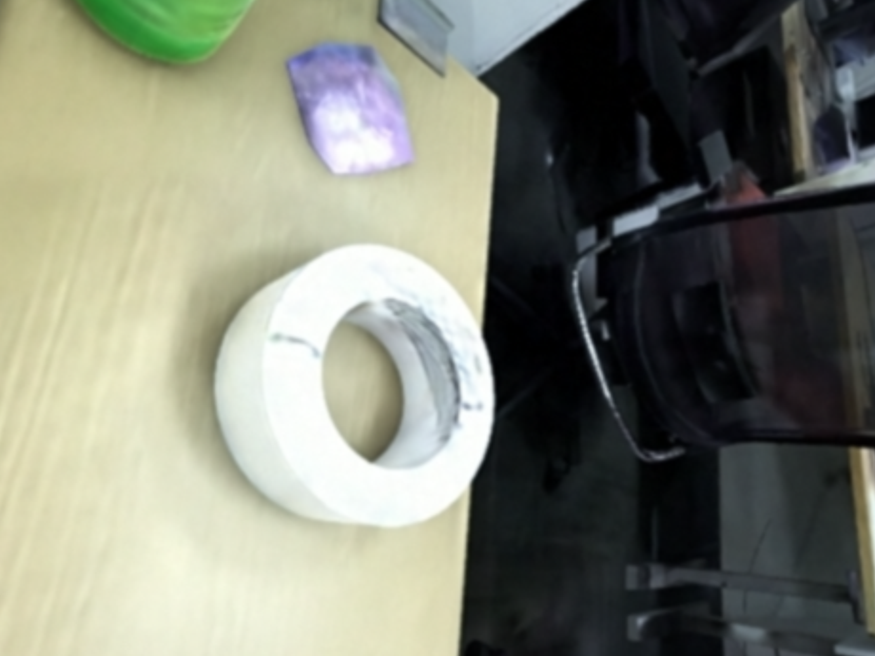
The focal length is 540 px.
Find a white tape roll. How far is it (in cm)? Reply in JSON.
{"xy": [307, 445], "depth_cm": 21.5}
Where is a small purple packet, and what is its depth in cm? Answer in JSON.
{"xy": [333, 90], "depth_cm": 29.5}
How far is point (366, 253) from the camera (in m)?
0.247
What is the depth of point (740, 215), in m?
0.981
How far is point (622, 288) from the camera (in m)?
1.148
